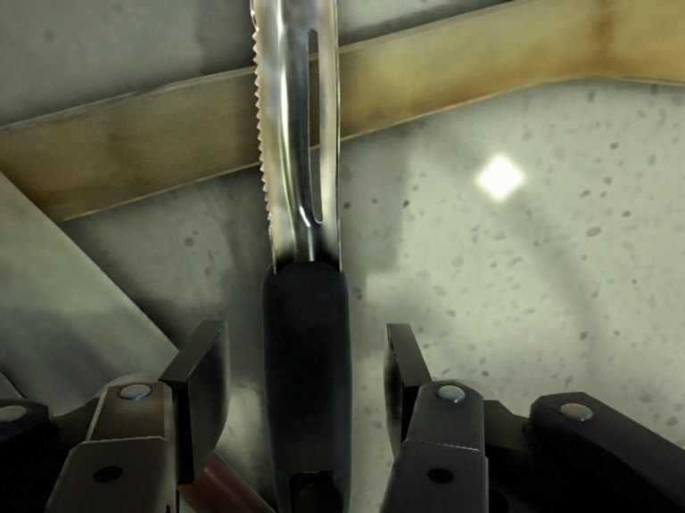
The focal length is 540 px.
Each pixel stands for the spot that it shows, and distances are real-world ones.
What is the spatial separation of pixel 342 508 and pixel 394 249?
0.295 ft

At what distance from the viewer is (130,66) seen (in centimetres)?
14.0

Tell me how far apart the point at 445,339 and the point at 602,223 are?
0.191ft

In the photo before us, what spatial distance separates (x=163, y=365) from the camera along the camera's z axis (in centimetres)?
16.1

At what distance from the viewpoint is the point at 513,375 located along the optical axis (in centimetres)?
17.7

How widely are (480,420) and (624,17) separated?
101 millimetres

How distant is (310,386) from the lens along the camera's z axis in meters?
0.150

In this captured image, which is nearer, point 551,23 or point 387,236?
point 551,23

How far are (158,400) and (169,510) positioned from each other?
0.078 feet

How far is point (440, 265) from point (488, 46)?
0.063m

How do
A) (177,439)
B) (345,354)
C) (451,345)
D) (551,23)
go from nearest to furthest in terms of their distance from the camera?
(177,439)
(551,23)
(345,354)
(451,345)

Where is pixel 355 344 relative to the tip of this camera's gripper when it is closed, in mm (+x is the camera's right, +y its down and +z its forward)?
(13, 1, 32)

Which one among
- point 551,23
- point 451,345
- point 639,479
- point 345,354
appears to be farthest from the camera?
point 451,345

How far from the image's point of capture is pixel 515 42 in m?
0.127

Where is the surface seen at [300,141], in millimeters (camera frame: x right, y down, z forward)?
(-10, -28, 131)

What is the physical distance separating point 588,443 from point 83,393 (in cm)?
14.4

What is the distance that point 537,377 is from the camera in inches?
6.99

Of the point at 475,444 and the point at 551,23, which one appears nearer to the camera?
the point at 475,444

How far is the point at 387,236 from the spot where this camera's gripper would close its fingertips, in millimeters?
44

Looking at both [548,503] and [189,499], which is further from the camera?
[189,499]

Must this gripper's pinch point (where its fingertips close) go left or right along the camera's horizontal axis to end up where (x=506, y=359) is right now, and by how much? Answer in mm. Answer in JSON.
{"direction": "right", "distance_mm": 62}

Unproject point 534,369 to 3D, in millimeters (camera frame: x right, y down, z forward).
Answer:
(63, 37, 176)

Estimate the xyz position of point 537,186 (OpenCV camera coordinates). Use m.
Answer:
(0.056, -0.020, 0.153)

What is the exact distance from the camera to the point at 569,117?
0.146 metres

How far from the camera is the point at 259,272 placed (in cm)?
16.2

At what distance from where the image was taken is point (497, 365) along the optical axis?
0.576 ft

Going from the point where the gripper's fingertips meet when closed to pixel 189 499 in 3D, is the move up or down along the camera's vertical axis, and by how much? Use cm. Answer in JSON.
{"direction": "down", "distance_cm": 5.5}
